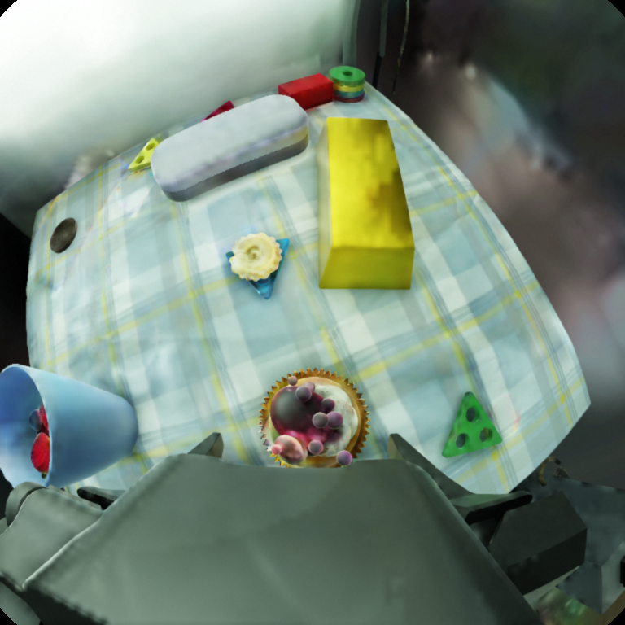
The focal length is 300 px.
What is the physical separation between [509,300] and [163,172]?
1.082 feet

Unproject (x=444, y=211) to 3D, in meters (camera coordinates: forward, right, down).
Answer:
(0.250, 0.125, -0.095)

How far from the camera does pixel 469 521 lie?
0.068 meters

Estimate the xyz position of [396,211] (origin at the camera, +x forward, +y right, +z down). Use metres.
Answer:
(0.197, 0.060, -0.072)

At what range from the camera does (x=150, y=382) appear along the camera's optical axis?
0.682ft

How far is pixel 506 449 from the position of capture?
0.619 ft

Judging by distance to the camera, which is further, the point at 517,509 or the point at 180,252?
the point at 180,252

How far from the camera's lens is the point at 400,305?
8.81 inches

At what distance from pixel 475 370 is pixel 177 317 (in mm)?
243

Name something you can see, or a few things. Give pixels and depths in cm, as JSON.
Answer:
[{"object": "round scalloped pastry", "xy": [251, 264], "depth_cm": 21.7}, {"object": "rounded case", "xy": [251, 126], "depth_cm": 23.5}, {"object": "berry topped cupcake", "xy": [327, 429], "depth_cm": 14.5}, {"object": "green triangle block", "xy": [472, 430], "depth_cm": 18.9}, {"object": "gold bar", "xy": [372, 189], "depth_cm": 20.3}, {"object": "dark brown disc", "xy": [66, 229], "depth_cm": 24.9}]

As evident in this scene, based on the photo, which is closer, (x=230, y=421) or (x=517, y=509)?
(x=517, y=509)

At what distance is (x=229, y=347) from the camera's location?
216mm

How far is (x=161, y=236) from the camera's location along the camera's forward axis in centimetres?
24.6

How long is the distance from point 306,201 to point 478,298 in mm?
173

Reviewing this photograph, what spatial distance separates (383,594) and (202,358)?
21.9 cm

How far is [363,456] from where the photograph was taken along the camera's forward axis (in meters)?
0.190

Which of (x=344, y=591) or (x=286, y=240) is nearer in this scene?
(x=344, y=591)

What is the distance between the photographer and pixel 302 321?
0.725 ft
